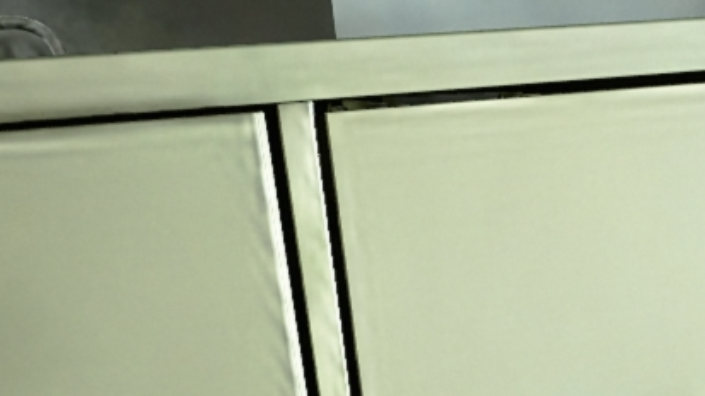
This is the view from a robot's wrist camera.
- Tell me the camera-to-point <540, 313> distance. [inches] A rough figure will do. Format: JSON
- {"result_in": 8}
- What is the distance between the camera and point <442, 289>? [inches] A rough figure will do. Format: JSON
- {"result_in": 8}
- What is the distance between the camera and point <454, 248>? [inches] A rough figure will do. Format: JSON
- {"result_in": 8}
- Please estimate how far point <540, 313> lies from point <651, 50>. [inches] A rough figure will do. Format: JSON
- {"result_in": 3}
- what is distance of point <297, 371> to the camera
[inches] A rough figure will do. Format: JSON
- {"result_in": 7}
